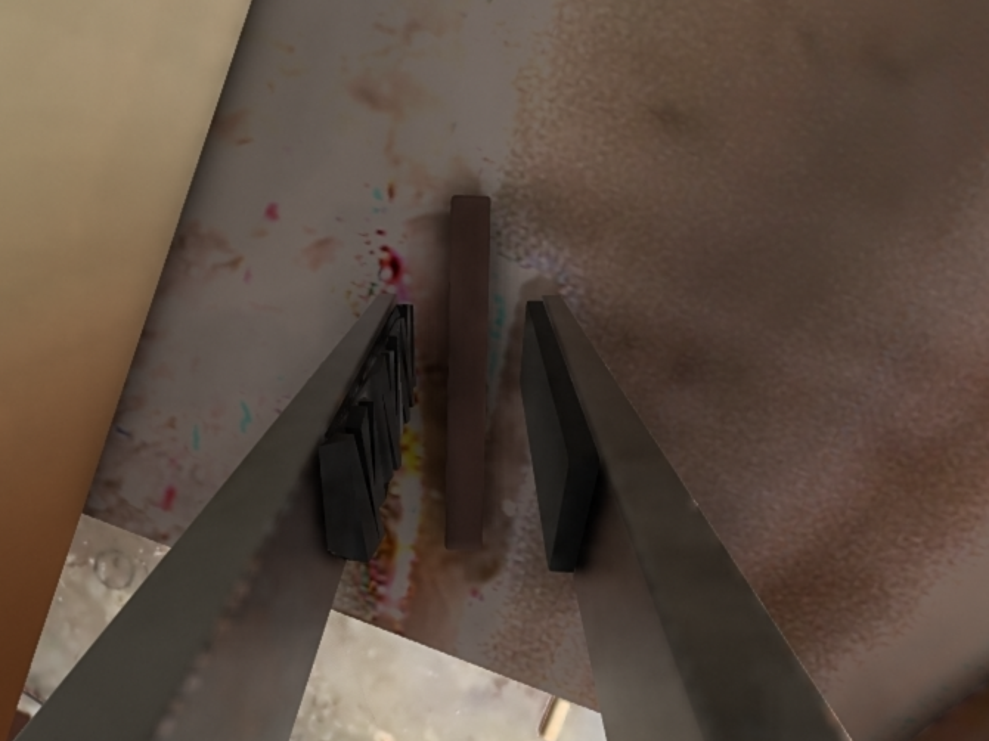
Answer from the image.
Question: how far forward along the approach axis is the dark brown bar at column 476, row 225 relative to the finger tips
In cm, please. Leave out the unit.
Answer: 1.9

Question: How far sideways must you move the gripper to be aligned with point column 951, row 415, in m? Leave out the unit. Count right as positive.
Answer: 0.118

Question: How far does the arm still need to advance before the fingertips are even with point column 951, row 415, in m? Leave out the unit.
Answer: 0.009

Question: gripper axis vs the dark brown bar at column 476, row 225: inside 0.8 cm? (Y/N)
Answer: N

